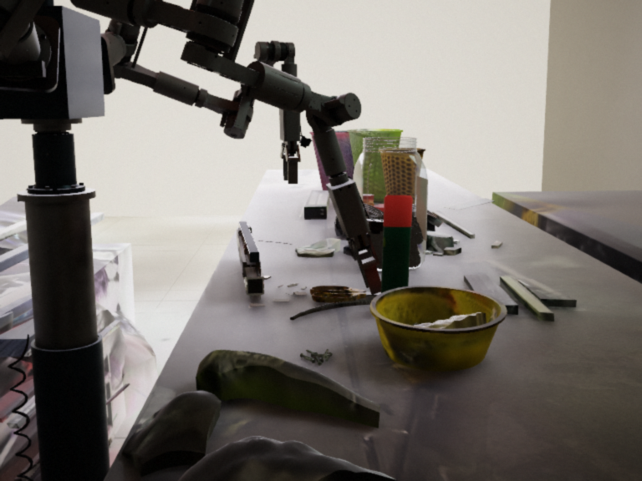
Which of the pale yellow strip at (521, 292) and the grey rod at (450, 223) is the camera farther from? the grey rod
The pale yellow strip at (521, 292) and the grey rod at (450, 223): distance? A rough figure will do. around 3 ft
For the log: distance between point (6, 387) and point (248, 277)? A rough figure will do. around 4 ft
